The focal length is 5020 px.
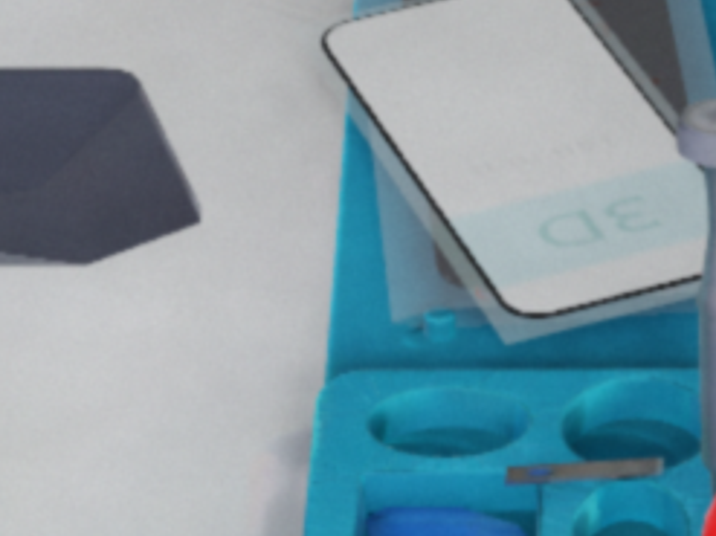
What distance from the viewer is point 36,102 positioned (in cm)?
91.8

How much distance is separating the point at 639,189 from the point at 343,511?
5.77 inches

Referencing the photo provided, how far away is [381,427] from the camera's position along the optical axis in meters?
1.183

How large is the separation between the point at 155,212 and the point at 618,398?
0.768 feet

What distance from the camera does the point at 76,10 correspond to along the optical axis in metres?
1.353

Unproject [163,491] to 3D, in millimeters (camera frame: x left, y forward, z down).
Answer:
(46, 1179, 52)

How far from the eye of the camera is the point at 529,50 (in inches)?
51.32

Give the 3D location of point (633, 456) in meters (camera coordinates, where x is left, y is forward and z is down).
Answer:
(-0.065, 1.178, 0.044)

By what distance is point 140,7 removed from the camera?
4.438ft

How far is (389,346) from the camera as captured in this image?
1.218 meters

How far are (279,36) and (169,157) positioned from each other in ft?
1.257

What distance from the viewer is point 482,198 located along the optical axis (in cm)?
124.9

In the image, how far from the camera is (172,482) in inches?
46.50

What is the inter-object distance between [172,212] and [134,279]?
26.4 centimetres
